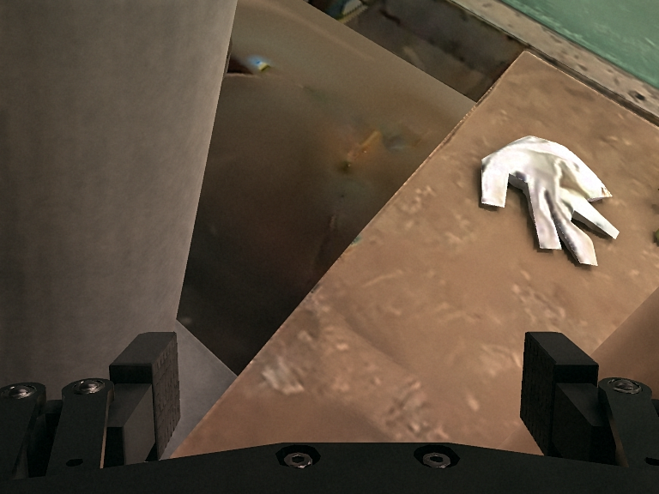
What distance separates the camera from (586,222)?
44.2cm

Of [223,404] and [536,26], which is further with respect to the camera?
[536,26]

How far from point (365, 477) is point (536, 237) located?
0.379m

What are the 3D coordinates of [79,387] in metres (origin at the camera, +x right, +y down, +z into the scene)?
(-0.039, 0.022, 0.100)

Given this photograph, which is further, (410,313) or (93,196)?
(410,313)

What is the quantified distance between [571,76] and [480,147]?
0.169m

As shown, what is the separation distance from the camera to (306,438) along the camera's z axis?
292 millimetres

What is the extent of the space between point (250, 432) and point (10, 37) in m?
0.186

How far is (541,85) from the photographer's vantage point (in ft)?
1.809

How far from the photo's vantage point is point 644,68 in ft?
2.029

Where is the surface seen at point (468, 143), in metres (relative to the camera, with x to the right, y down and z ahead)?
(0.101, -0.075, 0.469)

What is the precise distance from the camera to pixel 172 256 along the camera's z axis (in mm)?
319

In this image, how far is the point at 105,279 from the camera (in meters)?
0.281

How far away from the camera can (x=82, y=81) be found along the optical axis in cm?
19.5

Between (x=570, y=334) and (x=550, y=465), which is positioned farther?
(x=570, y=334)

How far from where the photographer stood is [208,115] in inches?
10.59

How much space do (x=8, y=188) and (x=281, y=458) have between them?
0.181 meters
